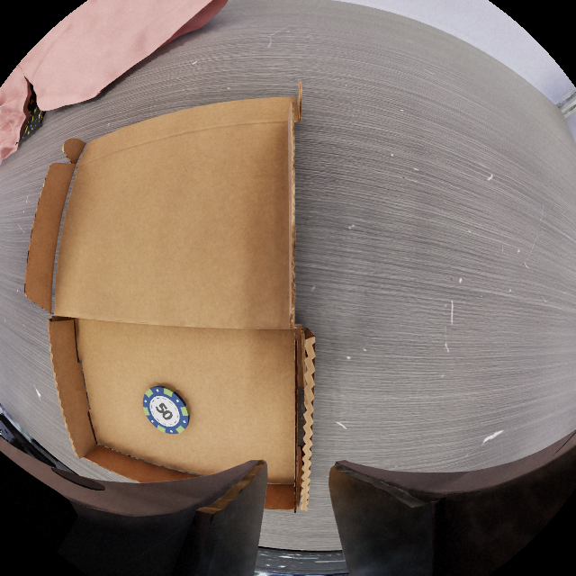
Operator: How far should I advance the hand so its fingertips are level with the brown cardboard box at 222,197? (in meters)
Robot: 0.071 meters
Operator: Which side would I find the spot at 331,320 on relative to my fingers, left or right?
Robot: Right
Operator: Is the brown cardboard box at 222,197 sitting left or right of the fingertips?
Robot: Left
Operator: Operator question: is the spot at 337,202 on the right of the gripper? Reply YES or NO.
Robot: YES
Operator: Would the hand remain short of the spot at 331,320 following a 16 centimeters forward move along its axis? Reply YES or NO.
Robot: NO
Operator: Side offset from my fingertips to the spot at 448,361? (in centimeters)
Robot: Right by 11.7 centimeters
